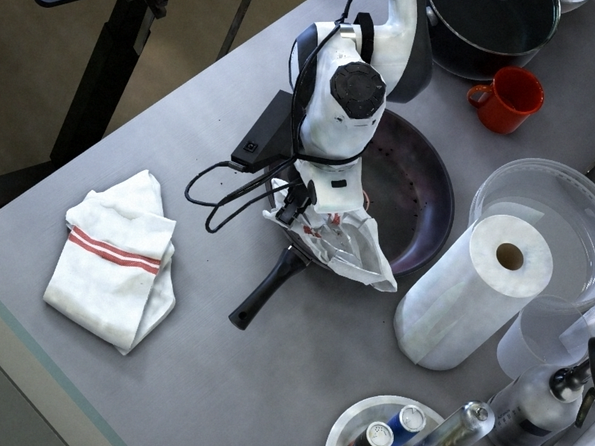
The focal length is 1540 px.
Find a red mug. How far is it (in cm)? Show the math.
Location: (508, 109)
Endpoints: (478, 118), (537, 79)
Apparent span = √((537 - 478)² + (118 - 79)²) = 71 px
Real span ≈ 11.5 cm
Depth = focal length × real span / apparent span = 1540 × 11.5 / 71 = 249.4 cm
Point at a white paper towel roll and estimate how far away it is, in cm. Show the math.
Location: (509, 280)
Endpoints: (444, 254), (510, 318)
Apparent span = √((510 - 444)² + (318 - 254)²) = 92 px
Real span ≈ 13.0 cm
Depth = focal length × real span / apparent span = 1540 × 13.0 / 92 = 217.6 cm
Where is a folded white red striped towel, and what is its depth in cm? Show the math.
Location: (94, 287)
Endpoints: (65, 214), (172, 287)
Apparent span = √((172 - 65)² + (287 - 214)²) = 130 px
Real span ≈ 18.8 cm
Depth = focal length × real span / apparent span = 1540 × 18.8 / 130 = 222.7 cm
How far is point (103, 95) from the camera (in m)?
2.99
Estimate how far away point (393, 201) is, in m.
2.44
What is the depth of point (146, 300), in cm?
221.9
